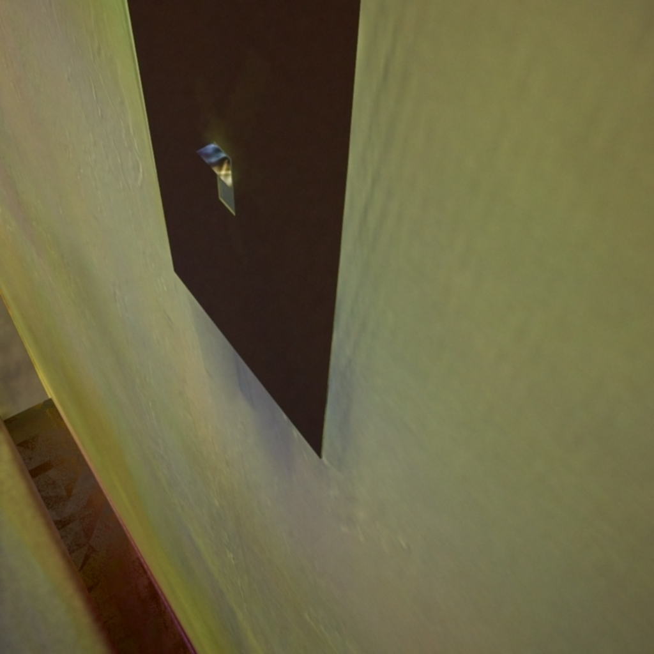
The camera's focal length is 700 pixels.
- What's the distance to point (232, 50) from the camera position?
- I'd say 12.1 cm.
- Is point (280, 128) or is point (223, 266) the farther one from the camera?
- Point (223, 266) is the more distant one.
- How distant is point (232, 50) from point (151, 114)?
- The distance is about 5.7 cm.
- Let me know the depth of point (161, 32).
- I'd say 14.3 cm.
